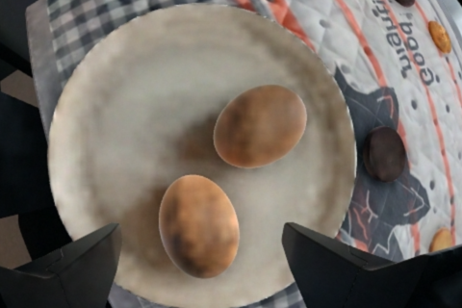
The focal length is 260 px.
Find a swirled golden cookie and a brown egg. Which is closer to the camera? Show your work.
Swirled golden cookie: at (435, 29), depth ~ 16.1 cm
Brown egg: at (277, 114), depth ~ 12.0 cm
Compare the depths: 12.0 < 16.1
Closer to the camera: brown egg
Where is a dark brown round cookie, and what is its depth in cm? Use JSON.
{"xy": [380, 158], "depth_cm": 16.2}
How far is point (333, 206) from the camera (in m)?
0.154
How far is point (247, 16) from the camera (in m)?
0.140
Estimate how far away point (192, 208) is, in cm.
12.3
